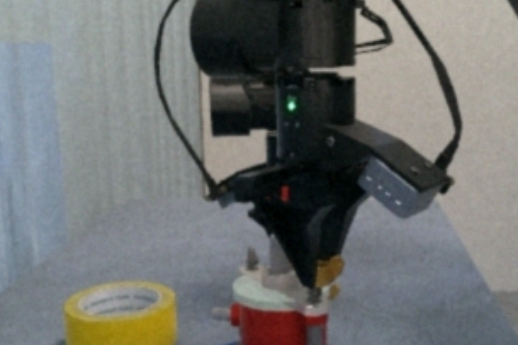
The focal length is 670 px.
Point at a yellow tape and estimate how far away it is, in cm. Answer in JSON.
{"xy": [119, 310], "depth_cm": 70.3}
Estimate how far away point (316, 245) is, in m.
0.48
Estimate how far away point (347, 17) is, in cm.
44.8
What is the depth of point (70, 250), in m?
0.98
